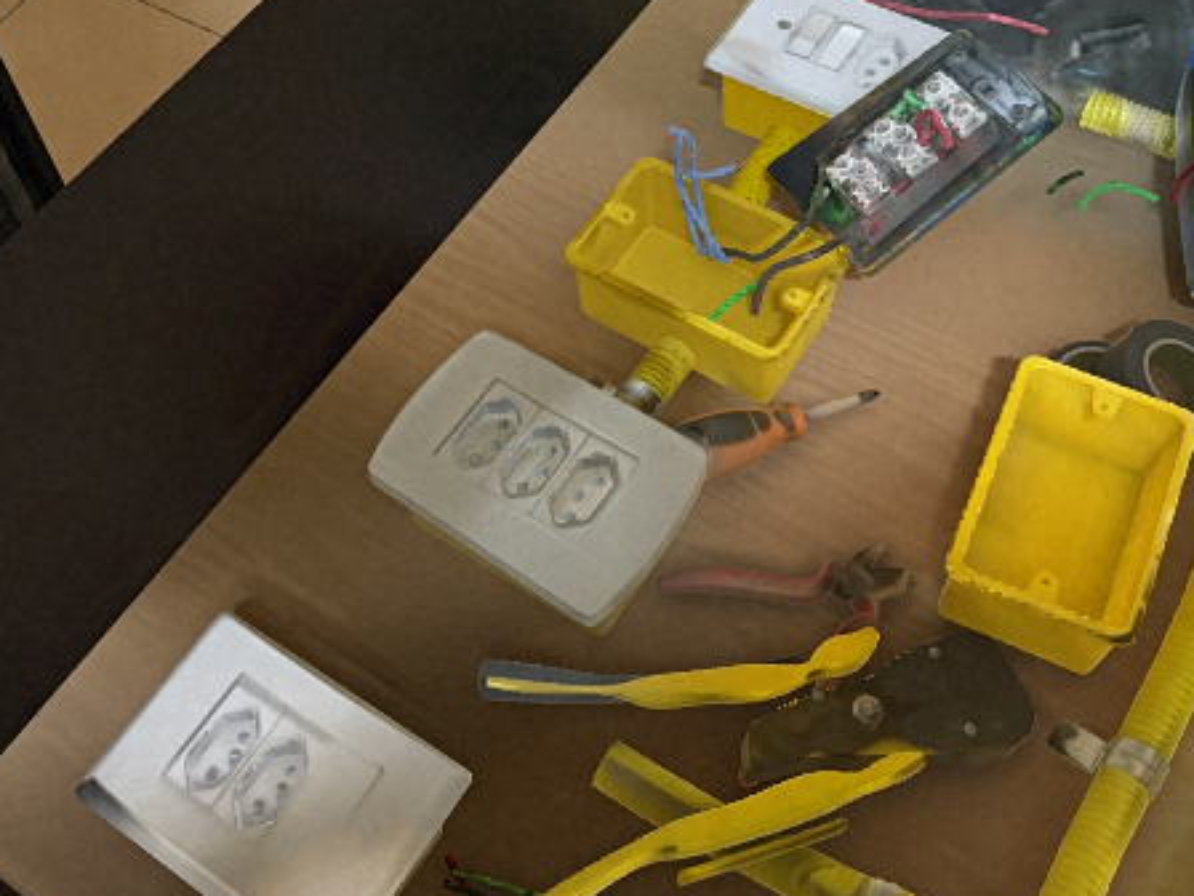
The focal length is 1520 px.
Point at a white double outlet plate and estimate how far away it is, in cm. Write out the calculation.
Location: (281, 798)
Opposite edges: (152, 695), (400, 882)
Size in the image = sqrt((400 - 152)^2 + (882 - 695)^2) = 311 px
Real size ≈ 11.4 cm
Distance = focal length * real size / size in the image = 1520 * 11.4 / 311 = 55.7 cm
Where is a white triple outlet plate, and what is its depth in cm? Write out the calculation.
Location: (563, 454)
Opposite edges: (420, 386), (665, 550)
Size in the image = sqrt((665 - 420)^2 + (550 - 386)^2) = 295 px
Real size ≈ 12.2 cm
Distance = focal length * real size / size in the image = 1520 * 12.2 / 295 = 62.9 cm
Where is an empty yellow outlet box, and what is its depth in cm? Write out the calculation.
Location: (1086, 444)
Opposite edges: (1022, 650), (1119, 384)
Size in the image = sqrt((1119 - 1022)^2 + (650 - 384)^2) = 283 px
Real size ≈ 11.1 cm
Distance = focal length * real size / size in the image = 1520 * 11.1 / 283 = 59.6 cm
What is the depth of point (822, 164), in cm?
65.2
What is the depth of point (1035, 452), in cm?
63.1
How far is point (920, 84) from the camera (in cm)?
64.6
